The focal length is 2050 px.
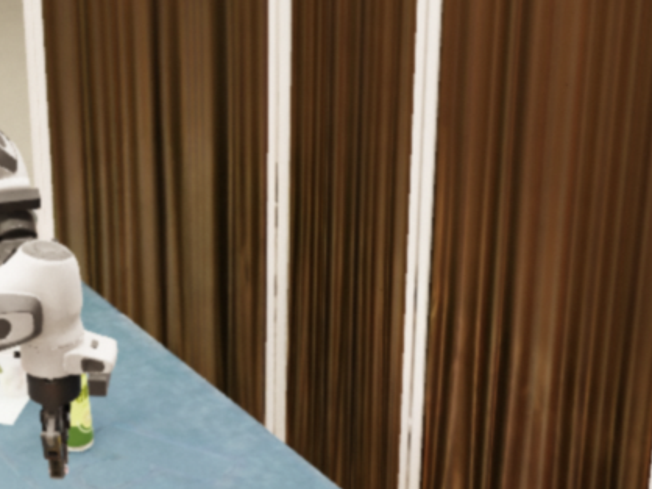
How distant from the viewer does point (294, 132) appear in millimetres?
4085

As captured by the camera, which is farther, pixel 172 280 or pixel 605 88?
pixel 172 280

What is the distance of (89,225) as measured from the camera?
14.288 feet

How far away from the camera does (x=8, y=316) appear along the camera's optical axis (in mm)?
2664

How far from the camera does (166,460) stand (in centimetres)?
332.1

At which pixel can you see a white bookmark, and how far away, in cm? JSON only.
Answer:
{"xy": [2, 408], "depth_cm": 344.9}

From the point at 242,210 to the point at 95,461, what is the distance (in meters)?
1.03

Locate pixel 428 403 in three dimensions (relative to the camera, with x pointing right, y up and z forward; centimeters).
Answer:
(18.9, -29.5, 379.9)

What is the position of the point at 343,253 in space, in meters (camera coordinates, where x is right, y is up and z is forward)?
(0.035, -0.018, 3.981)

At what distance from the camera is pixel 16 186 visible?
342.4 centimetres

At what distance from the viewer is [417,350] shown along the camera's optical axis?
376.3 centimetres

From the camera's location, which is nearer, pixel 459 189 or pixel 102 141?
pixel 459 189

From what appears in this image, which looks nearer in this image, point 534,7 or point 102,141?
point 534,7

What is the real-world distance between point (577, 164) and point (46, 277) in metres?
1.03

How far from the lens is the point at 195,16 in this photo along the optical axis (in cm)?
406.2

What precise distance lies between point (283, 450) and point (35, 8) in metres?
1.25

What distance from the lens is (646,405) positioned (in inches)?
133.90

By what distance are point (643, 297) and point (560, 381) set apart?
0.891 feet
